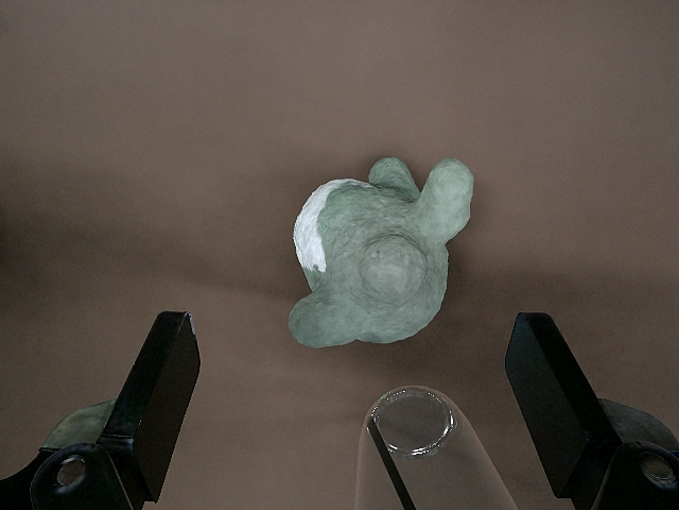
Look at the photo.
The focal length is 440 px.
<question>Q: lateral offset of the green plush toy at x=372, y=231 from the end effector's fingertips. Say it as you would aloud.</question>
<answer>eight millimetres right</answer>
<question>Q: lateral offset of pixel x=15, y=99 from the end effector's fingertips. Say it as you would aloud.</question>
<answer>one hundred seventy-five millimetres left</answer>
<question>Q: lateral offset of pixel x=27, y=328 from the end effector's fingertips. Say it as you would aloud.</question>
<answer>two hundred two millimetres left</answer>
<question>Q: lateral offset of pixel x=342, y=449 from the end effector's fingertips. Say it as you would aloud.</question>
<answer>four millimetres left</answer>
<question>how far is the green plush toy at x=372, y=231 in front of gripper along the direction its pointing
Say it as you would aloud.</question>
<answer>fifty-six millimetres</answer>
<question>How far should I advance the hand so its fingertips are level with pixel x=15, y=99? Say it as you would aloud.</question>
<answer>one hundred thirty-nine millimetres</answer>
